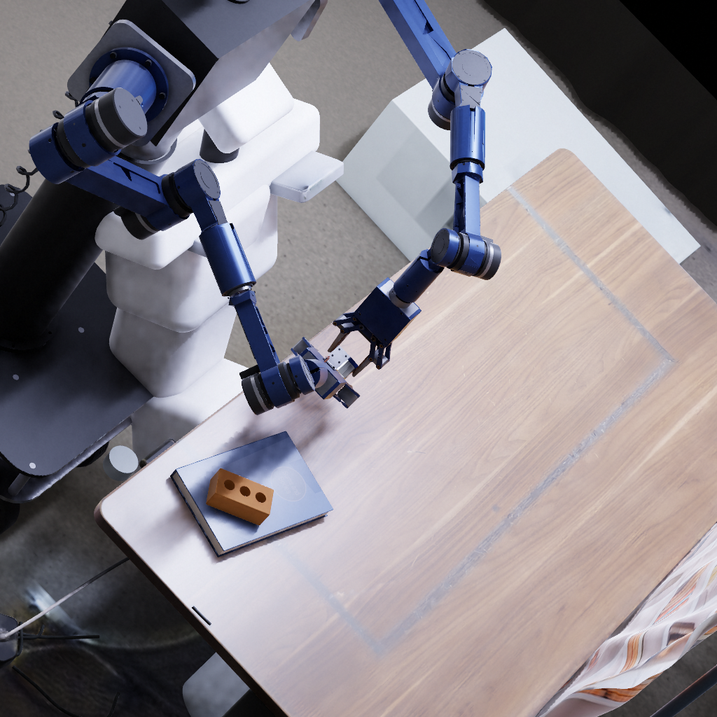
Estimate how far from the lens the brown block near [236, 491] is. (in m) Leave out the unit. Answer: 4.33
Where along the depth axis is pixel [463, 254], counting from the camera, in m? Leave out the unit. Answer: 4.35
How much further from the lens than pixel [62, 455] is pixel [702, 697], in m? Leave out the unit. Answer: 0.98
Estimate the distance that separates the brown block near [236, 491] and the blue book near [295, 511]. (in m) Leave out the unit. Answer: 0.13
